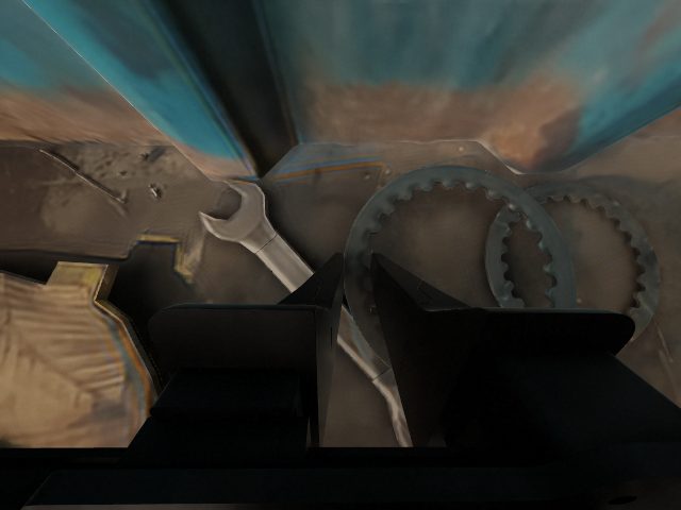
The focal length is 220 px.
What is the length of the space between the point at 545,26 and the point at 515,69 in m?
0.018

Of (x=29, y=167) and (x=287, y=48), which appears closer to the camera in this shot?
(x=287, y=48)

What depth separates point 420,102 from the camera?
12.9 centimetres

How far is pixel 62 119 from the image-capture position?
13.2 cm

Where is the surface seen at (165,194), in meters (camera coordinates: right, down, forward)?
(-0.121, -0.042, 0.151)

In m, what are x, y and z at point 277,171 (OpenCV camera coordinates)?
(-0.045, -0.060, 0.156)

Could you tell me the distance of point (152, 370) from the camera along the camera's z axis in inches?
4.46

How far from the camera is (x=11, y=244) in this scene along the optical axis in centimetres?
14.4

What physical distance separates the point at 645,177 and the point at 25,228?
0.437m

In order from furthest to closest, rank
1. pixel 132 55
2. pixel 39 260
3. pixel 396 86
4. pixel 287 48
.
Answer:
pixel 39 260 → pixel 396 86 → pixel 287 48 → pixel 132 55

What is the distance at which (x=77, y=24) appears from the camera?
2.59 inches

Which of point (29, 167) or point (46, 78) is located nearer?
point (46, 78)

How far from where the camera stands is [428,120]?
14.1cm

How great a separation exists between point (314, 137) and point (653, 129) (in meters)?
0.240

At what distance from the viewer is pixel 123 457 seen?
0.034 metres

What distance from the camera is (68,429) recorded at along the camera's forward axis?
10.3cm

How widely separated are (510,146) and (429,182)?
0.081m
